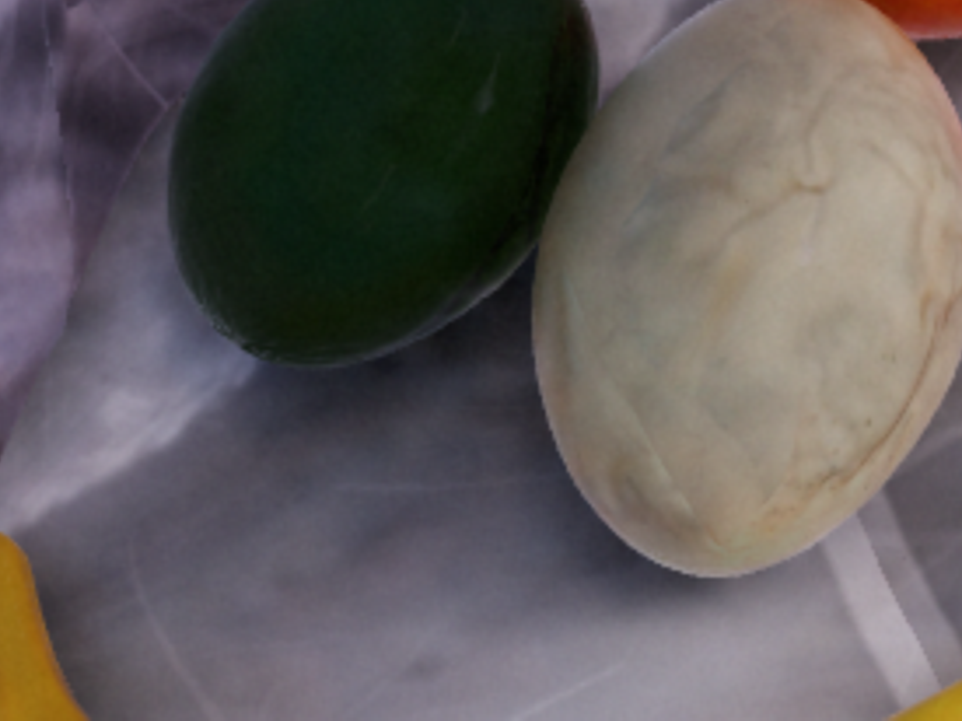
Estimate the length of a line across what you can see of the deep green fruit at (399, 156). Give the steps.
Actual size ≈ 5.6 cm
Edges: (246, 3), (514, 271)
Size in pixels = √((514 - 246)² + (271 - 3)²) = 379 px
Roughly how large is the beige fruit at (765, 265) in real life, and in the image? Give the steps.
Actual size ≈ 8.2 cm
Edges: (584, 493), (927, 63)
Size in pixels = √((927 - 584)² + (493 - 63)²) = 550 px
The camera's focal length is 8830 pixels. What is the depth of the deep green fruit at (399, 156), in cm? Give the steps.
Depth = focal length × actual size / size in pixels = 8830 × 5.6 / 379 = 130.5 cm
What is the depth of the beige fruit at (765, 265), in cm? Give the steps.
Depth = focal length × actual size / size in pixels = 8830 × 8.2 / 550 = 131.6 cm
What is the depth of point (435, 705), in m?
1.306
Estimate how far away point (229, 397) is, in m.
1.326
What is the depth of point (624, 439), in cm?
128.0
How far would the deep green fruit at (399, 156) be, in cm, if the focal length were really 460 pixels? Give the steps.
Depth = focal length × actual size / size in pixels = 460 × 5.6 / 379 = 6.8 cm
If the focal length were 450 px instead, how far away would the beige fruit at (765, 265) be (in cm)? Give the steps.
Depth = focal length × actual size / size in pixels = 450 × 8.2 / 550 = 6.7 cm
